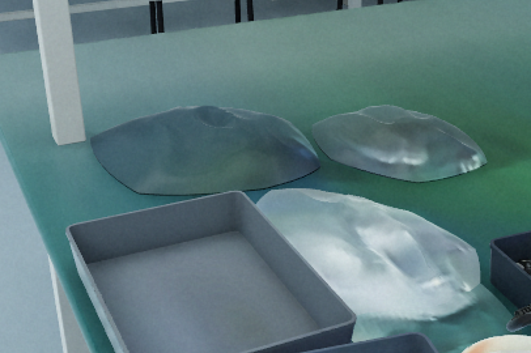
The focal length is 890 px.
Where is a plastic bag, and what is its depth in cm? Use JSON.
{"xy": [237, 148], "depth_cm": 88.0}
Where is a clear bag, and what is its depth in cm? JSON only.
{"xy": [406, 141], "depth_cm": 89.7}
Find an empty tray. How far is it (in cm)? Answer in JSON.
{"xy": [191, 315], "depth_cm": 66.1}
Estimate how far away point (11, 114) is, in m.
1.020
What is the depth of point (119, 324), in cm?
65.0
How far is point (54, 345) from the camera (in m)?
1.849
